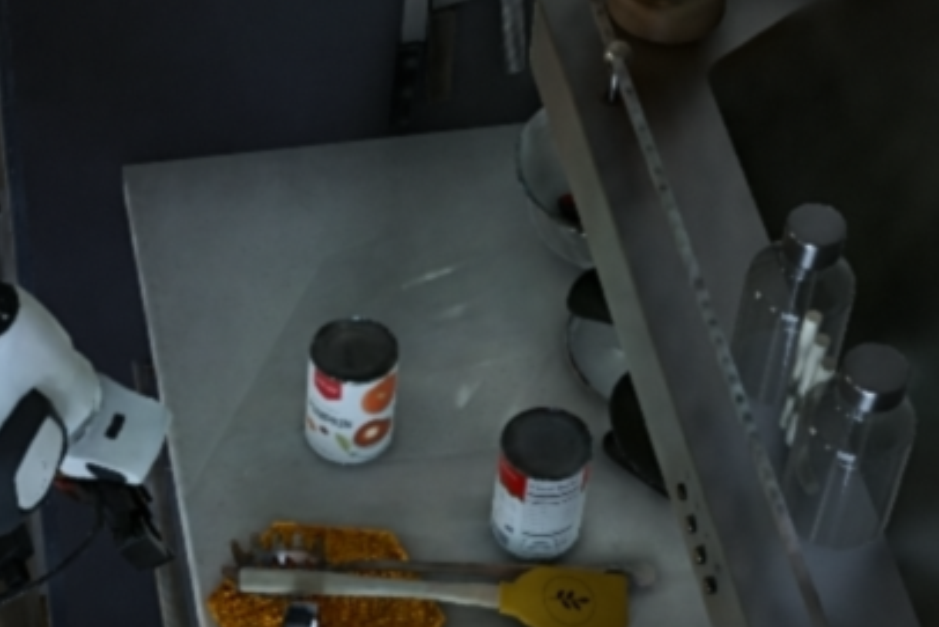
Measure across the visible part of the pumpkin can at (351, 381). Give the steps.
Real size ≈ 13.0 cm
Edges: (345, 465), (357, 317)
Size in the image = √((357 − 345)² + (465 − 317)²) = 148 px
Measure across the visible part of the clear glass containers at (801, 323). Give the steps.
Real size ≈ 4.8 cm
Edges: (738, 308), (843, 334)
Size in the image = √((843 − 738)² + (334 − 308)²) = 108 px
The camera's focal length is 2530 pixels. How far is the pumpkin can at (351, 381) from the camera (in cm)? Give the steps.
Depth = focal length × real size / size in the image = 2530 × 13.0 / 148 = 222.2 cm
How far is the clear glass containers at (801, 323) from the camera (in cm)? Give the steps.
Depth = focal length × real size / size in the image = 2530 × 4.8 / 108 = 112.4 cm
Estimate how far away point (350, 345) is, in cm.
210.9
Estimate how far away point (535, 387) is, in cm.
221.9
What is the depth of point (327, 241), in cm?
233.0
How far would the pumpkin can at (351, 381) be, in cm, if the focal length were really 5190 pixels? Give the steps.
Depth = focal length × real size / size in the image = 5190 × 13.0 / 148 = 455.9 cm
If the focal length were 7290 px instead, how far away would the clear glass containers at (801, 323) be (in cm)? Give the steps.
Depth = focal length × real size / size in the image = 7290 × 4.8 / 108 = 324.0 cm
